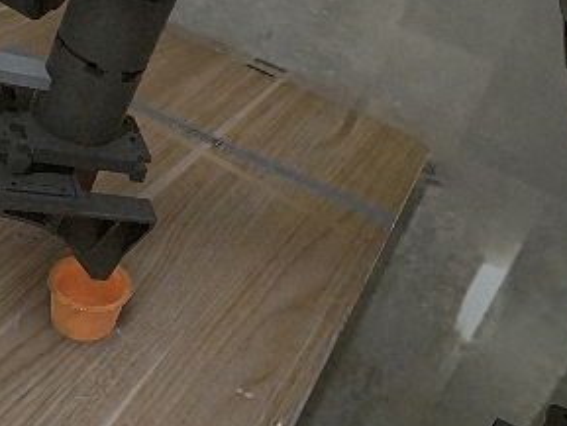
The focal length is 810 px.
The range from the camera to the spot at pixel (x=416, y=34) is 39.3 inches.
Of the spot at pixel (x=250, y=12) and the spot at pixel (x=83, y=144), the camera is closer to the spot at pixel (x=83, y=144).
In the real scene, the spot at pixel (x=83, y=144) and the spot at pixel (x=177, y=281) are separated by 9.0 inches, point to point.
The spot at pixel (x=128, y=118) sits 21.1 inches from the camera.
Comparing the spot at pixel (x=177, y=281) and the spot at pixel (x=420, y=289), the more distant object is the spot at pixel (x=420, y=289).
